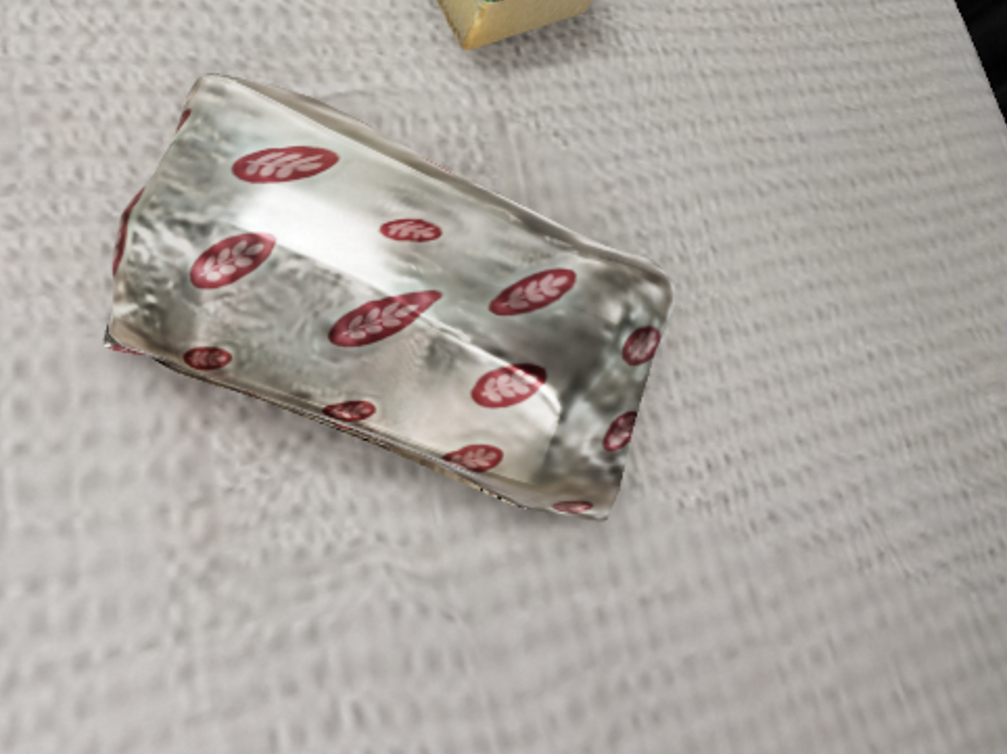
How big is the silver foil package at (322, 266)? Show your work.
Physical size ≈ 14.3 cm
Endpoints: (136, 194), (643, 390)
Size in the image = √((643 − 136)² + (390 − 194)²) = 544 px
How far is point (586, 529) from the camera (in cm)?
15.8
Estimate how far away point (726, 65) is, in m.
0.214
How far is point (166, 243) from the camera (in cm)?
11.5
